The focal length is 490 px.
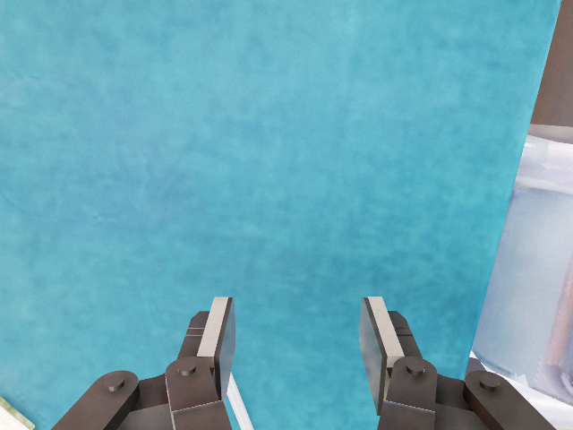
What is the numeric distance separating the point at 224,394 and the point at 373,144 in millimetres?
288

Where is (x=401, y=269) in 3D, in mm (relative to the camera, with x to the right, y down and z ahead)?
(99, 47, 426)

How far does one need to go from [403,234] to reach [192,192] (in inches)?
7.15

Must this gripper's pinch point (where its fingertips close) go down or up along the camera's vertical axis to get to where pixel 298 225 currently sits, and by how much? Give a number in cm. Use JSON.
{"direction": "up", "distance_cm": 3.1}

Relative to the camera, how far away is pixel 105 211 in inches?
16.62

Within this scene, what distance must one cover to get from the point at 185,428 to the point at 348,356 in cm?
35.3

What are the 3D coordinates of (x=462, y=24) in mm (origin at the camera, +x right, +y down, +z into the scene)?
(136, -147, 382)

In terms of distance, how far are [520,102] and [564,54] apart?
0.468 ft

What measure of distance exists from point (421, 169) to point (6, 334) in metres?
0.396

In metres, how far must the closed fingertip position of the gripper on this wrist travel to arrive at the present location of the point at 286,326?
0.268

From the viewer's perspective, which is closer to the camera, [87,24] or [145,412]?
[145,412]

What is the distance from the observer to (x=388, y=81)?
393mm

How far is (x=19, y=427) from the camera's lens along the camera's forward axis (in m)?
0.456

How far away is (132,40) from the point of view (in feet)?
1.285

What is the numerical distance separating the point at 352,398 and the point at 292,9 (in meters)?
0.339

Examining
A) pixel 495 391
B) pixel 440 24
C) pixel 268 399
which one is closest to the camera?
pixel 495 391

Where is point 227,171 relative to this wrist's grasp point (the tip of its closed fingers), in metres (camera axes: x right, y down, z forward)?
(-0.053, -0.076, 0.233)

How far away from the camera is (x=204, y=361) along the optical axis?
0.141 meters

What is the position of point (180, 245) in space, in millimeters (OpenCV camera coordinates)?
(-92, 26, 427)

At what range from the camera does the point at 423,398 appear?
127 millimetres

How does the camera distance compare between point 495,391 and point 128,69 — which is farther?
point 128,69

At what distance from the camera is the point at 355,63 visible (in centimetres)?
39.0

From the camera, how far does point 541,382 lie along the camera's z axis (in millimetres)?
613

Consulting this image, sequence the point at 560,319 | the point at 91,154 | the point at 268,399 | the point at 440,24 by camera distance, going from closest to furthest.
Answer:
the point at 440,24
the point at 91,154
the point at 268,399
the point at 560,319

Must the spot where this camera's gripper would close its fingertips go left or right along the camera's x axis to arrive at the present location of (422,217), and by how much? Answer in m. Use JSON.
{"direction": "right", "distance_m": 0.110}

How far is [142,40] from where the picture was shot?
391 mm

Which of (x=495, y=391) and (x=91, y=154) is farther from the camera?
(x=91, y=154)
